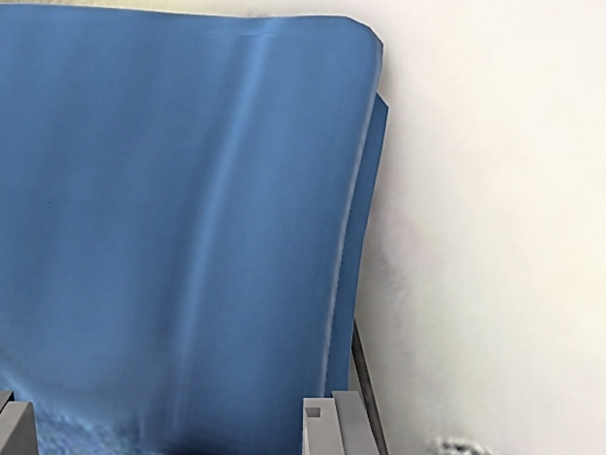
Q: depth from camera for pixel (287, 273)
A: Somewhere near 11.4 centimetres.
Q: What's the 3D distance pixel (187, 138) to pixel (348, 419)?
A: Looks like 7.4 centimetres.
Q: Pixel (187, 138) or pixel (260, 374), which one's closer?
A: The nearer one is pixel (260, 374).
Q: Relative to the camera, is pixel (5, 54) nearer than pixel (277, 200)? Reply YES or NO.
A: NO
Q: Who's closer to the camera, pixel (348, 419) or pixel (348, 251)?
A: The closer one is pixel (348, 419).
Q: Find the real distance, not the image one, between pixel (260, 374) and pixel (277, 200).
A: Somewhere around 3.2 centimetres.
